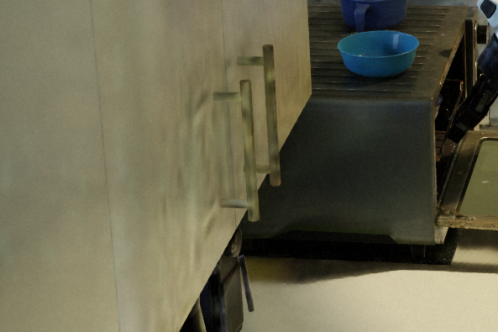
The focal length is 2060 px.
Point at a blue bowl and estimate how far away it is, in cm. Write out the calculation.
Position in the image: (369, 55)
Opposite edges: (341, 56), (415, 52)
Size in pixels = sqrt((415 - 341)^2 + (56 - 52)^2) = 74 px
Real size ≈ 10.5 cm
Distance from the camera = focal length * real size / size in pixels = 2060 * 10.5 / 74 = 292.3 cm
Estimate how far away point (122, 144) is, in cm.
164.3
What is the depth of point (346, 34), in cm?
313.3
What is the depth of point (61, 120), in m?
1.492
